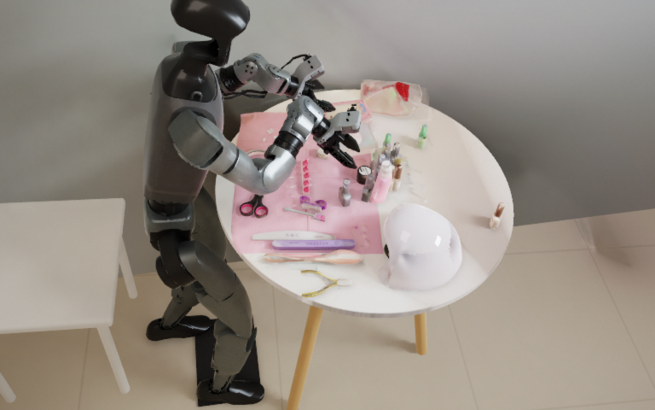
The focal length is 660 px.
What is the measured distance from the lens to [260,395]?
6.531 feet

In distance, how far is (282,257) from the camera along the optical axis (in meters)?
1.396

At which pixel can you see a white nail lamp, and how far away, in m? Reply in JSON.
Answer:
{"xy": [416, 234], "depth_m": 1.351}

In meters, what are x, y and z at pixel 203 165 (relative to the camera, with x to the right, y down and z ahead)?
(-0.238, -0.076, 1.259)

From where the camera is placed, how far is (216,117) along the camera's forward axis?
4.151 feet

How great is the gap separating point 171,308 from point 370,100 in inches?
34.83

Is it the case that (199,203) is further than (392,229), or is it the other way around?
(199,203)

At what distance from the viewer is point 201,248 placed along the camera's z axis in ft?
4.995

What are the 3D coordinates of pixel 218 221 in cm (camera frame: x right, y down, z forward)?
(-29.2, 4.5, 176.1)

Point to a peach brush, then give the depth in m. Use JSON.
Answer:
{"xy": [344, 259], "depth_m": 1.394}

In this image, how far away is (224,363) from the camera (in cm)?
180.3

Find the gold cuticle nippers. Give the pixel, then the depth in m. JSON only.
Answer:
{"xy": [339, 282], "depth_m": 1.374}

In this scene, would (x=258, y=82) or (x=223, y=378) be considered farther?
(x=223, y=378)

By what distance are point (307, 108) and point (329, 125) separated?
0.238 feet

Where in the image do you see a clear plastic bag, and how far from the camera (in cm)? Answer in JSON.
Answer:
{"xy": [400, 93], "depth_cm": 172.8}

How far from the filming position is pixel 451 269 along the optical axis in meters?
1.388

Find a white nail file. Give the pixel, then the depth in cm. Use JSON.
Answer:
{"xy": [306, 235], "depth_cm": 145.6}

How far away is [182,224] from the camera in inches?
59.43

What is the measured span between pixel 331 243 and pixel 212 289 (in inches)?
12.58

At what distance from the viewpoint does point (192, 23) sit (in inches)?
45.54

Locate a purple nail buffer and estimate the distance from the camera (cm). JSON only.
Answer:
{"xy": [331, 243], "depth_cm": 143.4}

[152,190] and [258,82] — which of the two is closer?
[152,190]

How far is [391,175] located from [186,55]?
1.725ft
